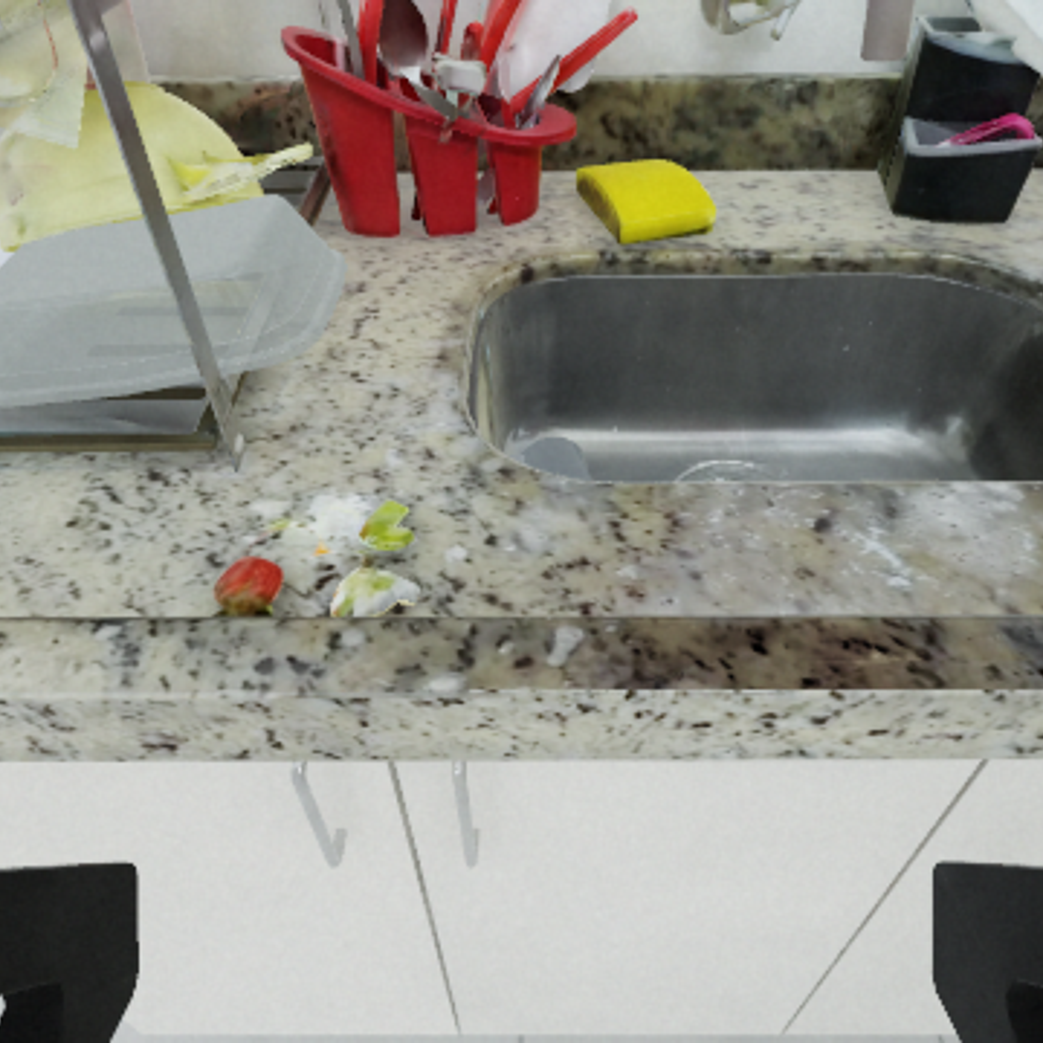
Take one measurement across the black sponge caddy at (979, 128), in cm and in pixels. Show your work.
Actual size ≈ 12.5 cm
Opposite edges: (895, 106), (1042, 146)
Size in the image = √((1042 - 895)² + (146 - 106)²) = 152 px
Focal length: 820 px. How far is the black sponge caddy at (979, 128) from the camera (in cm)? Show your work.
Depth = focal length × actual size / size in the image = 820 × 12.5 / 152 = 67.4 cm
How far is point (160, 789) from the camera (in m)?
0.51
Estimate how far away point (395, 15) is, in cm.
59.0
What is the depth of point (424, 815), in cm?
53.8
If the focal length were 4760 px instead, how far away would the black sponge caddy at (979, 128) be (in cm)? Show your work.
Depth = focal length × actual size / size in the image = 4760 × 12.5 / 152 = 391.4 cm
